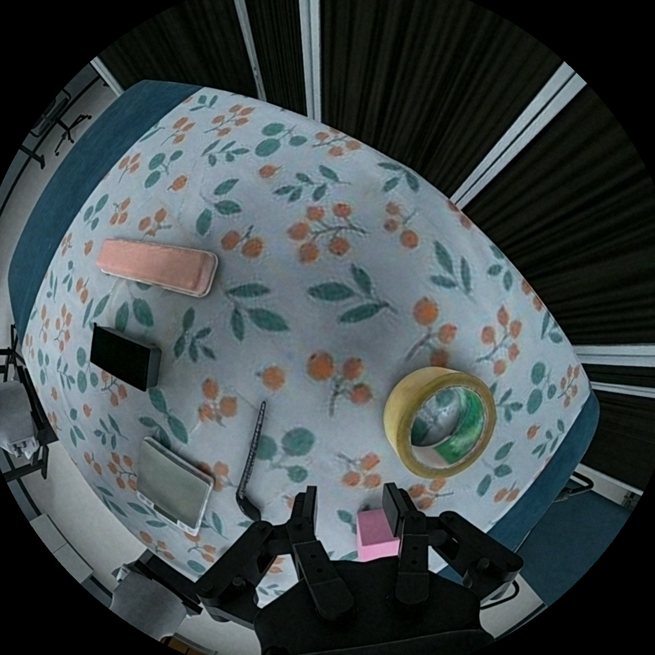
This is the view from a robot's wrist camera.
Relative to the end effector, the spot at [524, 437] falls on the right.
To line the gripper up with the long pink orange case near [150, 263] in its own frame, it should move 216 mm to the left and 193 mm up.
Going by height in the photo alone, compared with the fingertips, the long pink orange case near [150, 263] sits higher.
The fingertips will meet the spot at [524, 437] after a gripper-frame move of 249 mm to the right, 26 mm down and 95 mm forward.
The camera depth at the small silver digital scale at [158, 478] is 213 mm.
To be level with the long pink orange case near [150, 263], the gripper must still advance 72 mm.
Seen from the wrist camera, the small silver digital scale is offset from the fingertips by 224 mm to the left.
